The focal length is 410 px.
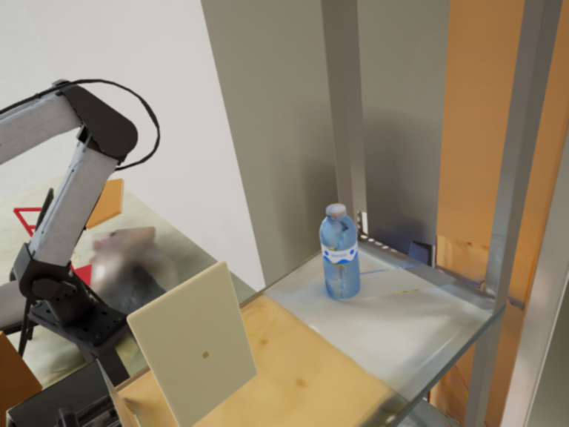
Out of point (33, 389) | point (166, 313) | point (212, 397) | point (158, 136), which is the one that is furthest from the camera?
point (33, 389)

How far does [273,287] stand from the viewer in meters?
0.739

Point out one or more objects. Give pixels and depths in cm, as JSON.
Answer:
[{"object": "blue water bottle", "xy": [344, 263], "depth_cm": 64.4}, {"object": "beige rectangular panel", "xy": [201, 342], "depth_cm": 25.7}]

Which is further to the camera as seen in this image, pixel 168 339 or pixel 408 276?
pixel 408 276

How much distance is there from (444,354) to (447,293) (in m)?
0.121

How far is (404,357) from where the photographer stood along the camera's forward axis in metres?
0.577

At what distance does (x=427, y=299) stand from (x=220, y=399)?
0.463m

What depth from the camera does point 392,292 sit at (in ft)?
2.249

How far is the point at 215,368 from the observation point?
0.273 meters

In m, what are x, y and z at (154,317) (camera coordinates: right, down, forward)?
(-0.071, 0.057, 0.228)

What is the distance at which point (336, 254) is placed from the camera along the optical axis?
63.4 centimetres

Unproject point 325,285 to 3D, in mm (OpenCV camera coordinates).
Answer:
(72, 125, 724)

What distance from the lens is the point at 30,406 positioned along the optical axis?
1.668 feet

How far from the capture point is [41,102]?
1.926 feet

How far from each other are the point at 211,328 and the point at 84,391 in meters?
0.396

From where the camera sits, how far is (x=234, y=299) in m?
0.263

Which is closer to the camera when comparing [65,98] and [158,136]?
[65,98]

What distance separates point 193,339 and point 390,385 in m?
0.382
